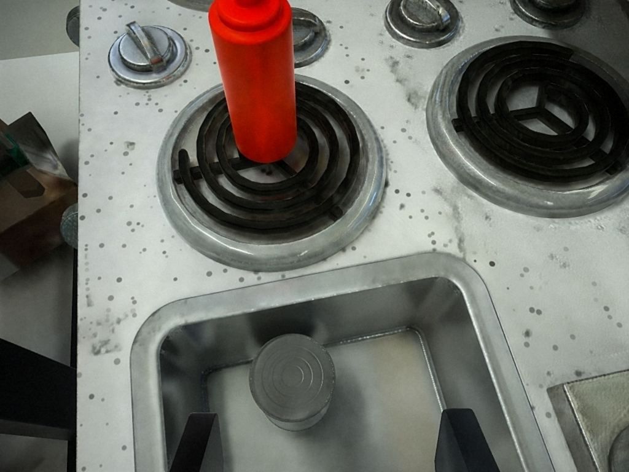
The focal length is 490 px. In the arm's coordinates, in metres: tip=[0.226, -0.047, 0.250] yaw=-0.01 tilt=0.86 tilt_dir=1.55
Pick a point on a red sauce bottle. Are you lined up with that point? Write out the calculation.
Red sauce bottle: pixel (257, 112)
Going straight down, the gripper lands at: (319, 450)
Error right in the image ≈ -0.031 m
Error up in the image ≈ 0.143 m
Image right, in the arm's axes = (cos(yaw), sin(yaw)) = (cos(-0.01), sin(-0.01)) = (1.000, -0.010)
Image up, in the arm's axes = (-sin(yaw), cos(yaw)) = (0.010, 1.000)
Move = error right * image right + error up * image up = -0.031 * (1.000, -0.010) + 0.143 * (0.010, 1.000) = (-0.030, 0.143) m
Target = tip + move = (0.226, -0.047) + (-0.030, 0.143) = (0.196, 0.096) m
Distance to move = sqrt((-0.030)^2 + 0.143^2) = 0.146 m
Lined up (within 0.02 m)? 0.146 >= 0.02, so no
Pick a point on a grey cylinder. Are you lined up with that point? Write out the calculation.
Grey cylinder: pixel (300, 364)
Going straight down, the gripper lands at: (319, 450)
Error right in the image ≈ -0.010 m
Error up in the image ≈ 0.039 m
Image right, in the arm's axes = (cos(yaw), sin(yaw)) = (cos(-0.01), sin(-0.01)) = (1.000, -0.010)
Image up, in the arm's axes = (-sin(yaw), cos(yaw)) = (0.010, 1.000)
Move = error right * image right + error up * image up = -0.010 * (1.000, -0.010) + 0.039 * (0.010, 1.000) = (-0.010, 0.039) m
Target = tip + move = (0.226, -0.047) + (-0.010, 0.039) = (0.216, -0.008) m
Distance to move = sqrt((-0.010)^2 + 0.039^2) = 0.040 m
Lined up (within 0.02 m)? 0.040 >= 0.02, so no
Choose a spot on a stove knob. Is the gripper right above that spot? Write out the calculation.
Stove knob: pixel (143, 56)
Going straight down, the gripper lands at: (319, 450)
Error right in the image ≈ -0.113 m
Error up in the image ≈ 0.230 m
Image right, in the arm's axes = (cos(yaw), sin(yaw)) = (cos(-0.01), sin(-0.01)) = (1.000, -0.010)
Image up, in the arm's axes = (-sin(yaw), cos(yaw)) = (0.010, 1.000)
Move = error right * image right + error up * image up = -0.113 * (1.000, -0.010) + 0.230 * (0.010, 1.000) = (-0.111, 0.231) m
Target = tip + move = (0.226, -0.047) + (-0.111, 0.231) = (0.115, 0.184) m
Distance to move = sqrt((-0.111)^2 + 0.231^2) = 0.256 m
Lined up (within 0.02 m)? 0.256 >= 0.02, so no
